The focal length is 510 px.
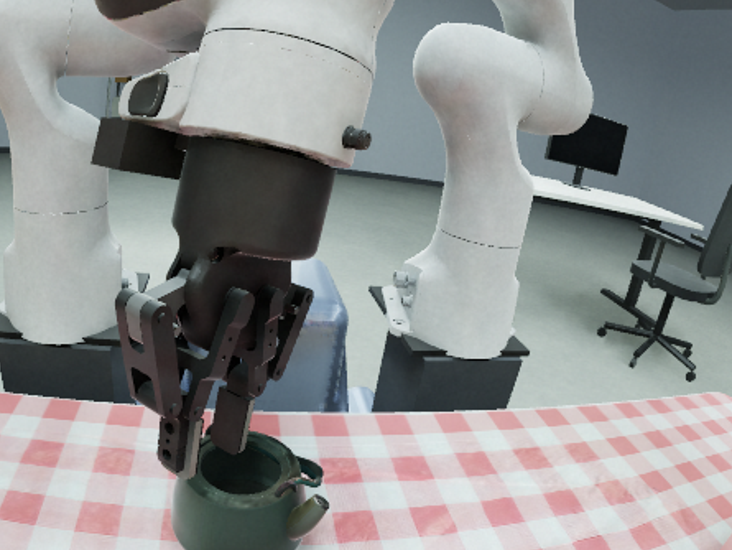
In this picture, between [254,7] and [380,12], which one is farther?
[380,12]

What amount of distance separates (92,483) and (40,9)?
0.418 m

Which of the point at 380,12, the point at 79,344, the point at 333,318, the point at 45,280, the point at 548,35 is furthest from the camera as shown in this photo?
the point at 333,318

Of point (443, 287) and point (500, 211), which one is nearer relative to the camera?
point (500, 211)

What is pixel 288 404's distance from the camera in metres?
0.654

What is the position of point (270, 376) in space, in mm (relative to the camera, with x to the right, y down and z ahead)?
(-56, 60, 291)

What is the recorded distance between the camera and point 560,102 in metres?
0.543

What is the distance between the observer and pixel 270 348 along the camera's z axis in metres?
0.268

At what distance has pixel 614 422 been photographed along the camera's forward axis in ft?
1.679

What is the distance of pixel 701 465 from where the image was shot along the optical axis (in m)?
0.443

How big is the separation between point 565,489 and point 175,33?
45.2 centimetres

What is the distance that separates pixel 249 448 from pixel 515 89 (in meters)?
0.437

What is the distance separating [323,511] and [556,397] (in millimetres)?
1927

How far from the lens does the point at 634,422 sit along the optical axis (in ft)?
1.692

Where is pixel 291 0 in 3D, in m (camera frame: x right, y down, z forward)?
(-0.031, -0.117, 0.194)

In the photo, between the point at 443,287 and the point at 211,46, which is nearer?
the point at 211,46

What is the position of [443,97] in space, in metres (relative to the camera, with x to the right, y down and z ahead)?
(0.082, -0.186, 0.508)

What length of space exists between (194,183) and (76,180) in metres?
0.318

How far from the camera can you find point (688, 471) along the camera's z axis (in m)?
0.431

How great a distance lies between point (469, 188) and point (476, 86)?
0.397ft

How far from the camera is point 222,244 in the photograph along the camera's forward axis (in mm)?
211

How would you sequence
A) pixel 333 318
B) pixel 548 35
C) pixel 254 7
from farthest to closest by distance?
pixel 333 318 > pixel 548 35 > pixel 254 7

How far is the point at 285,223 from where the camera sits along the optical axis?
218 millimetres
